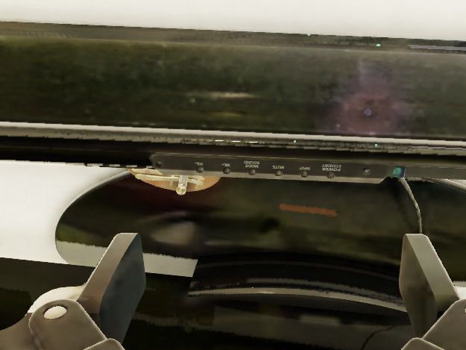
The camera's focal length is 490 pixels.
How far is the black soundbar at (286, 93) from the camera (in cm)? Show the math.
True size ~ 7.4 cm
Endpoints: (283, 179), (289, 32)
Size in pixels = sqrt((289 - 283)**2 + (179 - 32)**2) = 147 px
Depth = focal length * true size / size in pixels = 490 * 7.4 / 147 = 24.7 cm
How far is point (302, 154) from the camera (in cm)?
23.3
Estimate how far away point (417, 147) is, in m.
0.230
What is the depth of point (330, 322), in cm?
33.6
